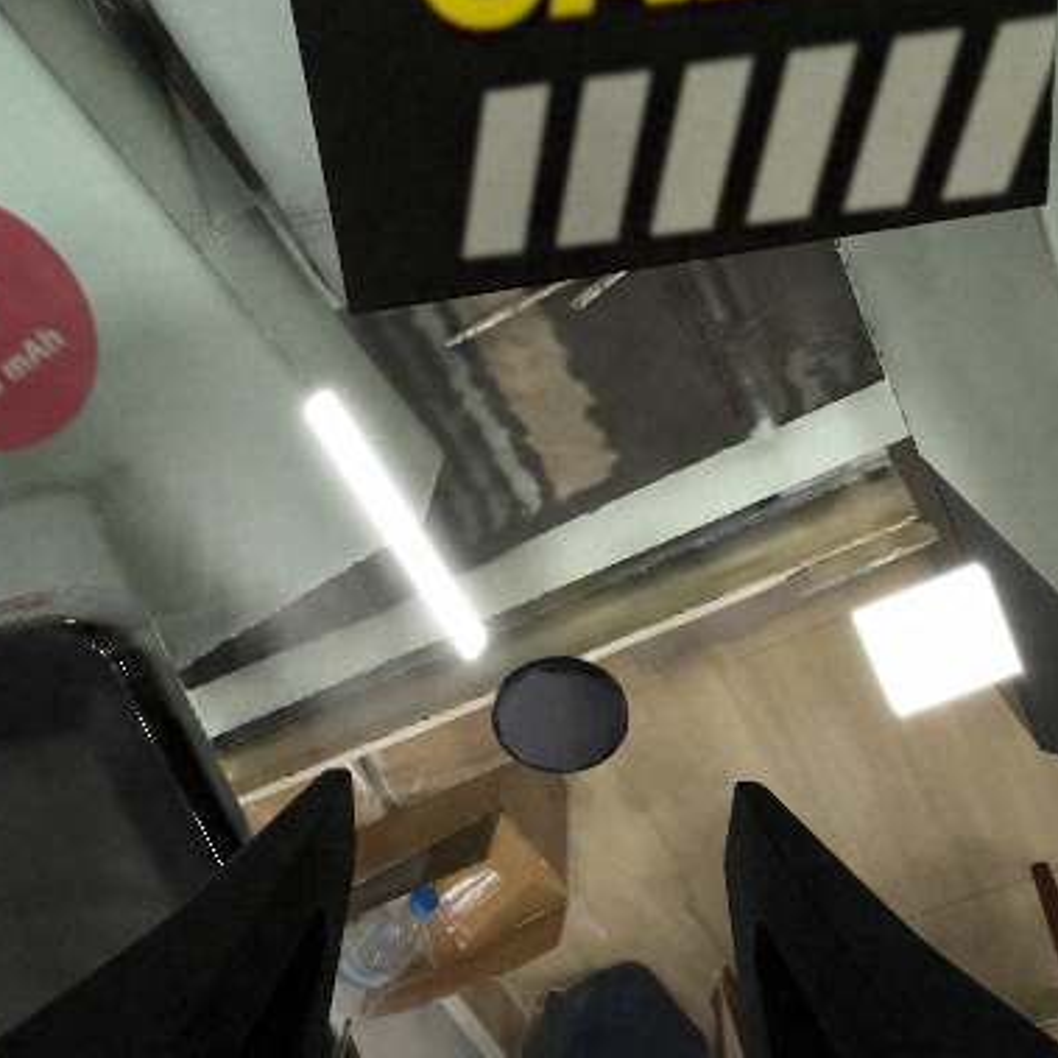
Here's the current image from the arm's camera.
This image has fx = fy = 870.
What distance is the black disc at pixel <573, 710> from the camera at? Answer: ~12.5 cm.
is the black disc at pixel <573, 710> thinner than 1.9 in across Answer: Yes.
